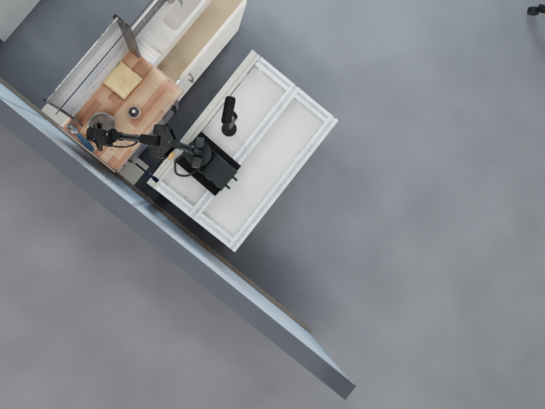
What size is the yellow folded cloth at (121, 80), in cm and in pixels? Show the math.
True span ≈ 10.3 cm
Endpoints: (113, 91), (131, 69)
Span in pixels = sqrt((131 - 113)^2 + (91 - 69)^2) = 28 px
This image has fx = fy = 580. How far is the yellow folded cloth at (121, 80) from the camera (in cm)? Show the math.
Distance from the camera = focal length * true span / span in pixels = 580 * 10.3 / 28 = 213.4 cm
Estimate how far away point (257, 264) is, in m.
2.72
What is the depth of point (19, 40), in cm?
262.6
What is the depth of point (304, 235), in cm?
274.5
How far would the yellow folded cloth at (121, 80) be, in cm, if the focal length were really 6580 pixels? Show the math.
Distance from the camera = focal length * true span / span in pixels = 6580 * 10.3 / 28 = 2420.5 cm
